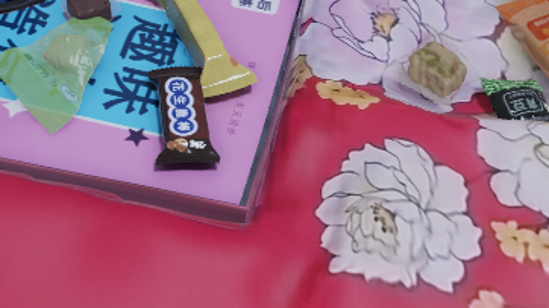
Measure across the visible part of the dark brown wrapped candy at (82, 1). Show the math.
Actual span ≈ 4.0 cm
Edges: (62, 1), (119, 1)
Span in pixels = 119 - 62 = 57 px
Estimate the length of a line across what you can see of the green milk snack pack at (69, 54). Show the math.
Actual span ≈ 8.1 cm
Edges: (19, 100), (107, 21)
Span in pixels = √((107 - 19)² + (100 - 21)²) = 118 px
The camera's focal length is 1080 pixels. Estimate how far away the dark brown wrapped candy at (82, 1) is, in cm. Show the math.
Distance = focal length · actual span / span in pixels = 1080 · 4.0 / 57 = 75.8 cm
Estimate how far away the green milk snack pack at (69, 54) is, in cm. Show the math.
Distance = focal length · actual span / span in pixels = 1080 · 8.1 / 118 = 74.1 cm
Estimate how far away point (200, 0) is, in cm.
80.0
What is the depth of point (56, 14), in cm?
77.6
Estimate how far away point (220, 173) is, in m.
0.718
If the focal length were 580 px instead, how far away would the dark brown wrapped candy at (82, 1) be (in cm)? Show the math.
Distance = focal length · actual span / span in pixels = 580 · 4.0 / 57 = 40.7 cm
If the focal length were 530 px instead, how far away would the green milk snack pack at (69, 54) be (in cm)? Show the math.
Distance = focal length · actual span / span in pixels = 530 · 8.1 / 118 = 36.4 cm
